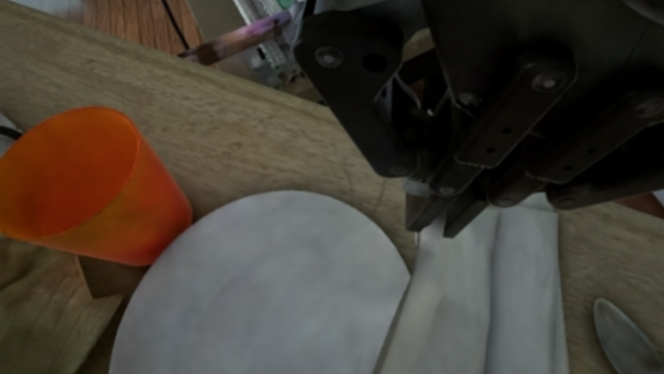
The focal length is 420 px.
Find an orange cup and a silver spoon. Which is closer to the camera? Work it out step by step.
Orange cup: at (78, 195), depth ≈ 26.6 cm
Silver spoon: at (626, 356), depth ≈ 23.0 cm
Comparison: 23.0 < 26.6
Closer: silver spoon
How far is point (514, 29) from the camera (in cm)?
8.5
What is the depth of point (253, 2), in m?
0.475
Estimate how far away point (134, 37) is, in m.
1.729
